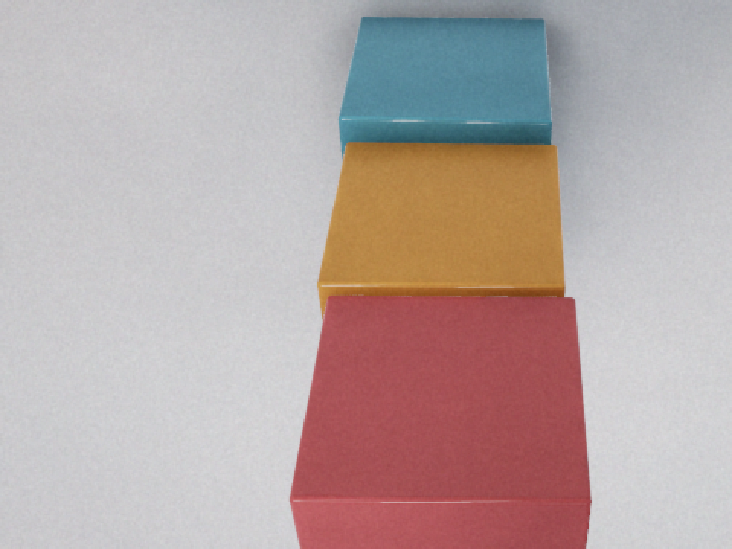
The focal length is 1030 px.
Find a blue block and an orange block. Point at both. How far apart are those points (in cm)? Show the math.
Blue block: pixel (392, 63), depth ≈ 20.6 cm
Orange block: pixel (450, 212), depth ≈ 17.8 cm
Gap in the image plane ≈ 3.4 cm
Depth gap = 20.6 - 17.8 = 2.8 cm
Total distance = √(gap in the image plane² + depth gap²) = √(3.4² + 2.8²) = 4.4 cm
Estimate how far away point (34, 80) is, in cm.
23.3
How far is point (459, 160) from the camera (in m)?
0.189
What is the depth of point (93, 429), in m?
0.317
